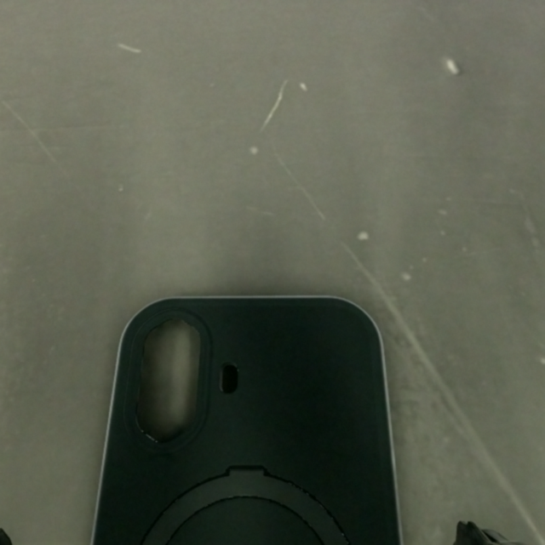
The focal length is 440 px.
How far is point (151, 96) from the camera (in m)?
0.182
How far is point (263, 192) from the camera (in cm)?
16.2
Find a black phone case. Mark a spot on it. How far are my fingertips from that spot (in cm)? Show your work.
Where the fingertips would meet: at (233, 509), depth ≈ 8.8 cm
Black phone case: at (302, 369), depth ≈ 12.3 cm
Forward = object depth - fingertip depth = 12.3 - 8.8 = 3.5 cm
Right of the fingertips ≈ 1.6 cm
Down from the fingertips ≈ -2.0 cm
Total distance = √(forward² + right² + down²) = √(3.5² + 1.6² + (-2.0)²) = 4.3 cm
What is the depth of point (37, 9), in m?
0.205
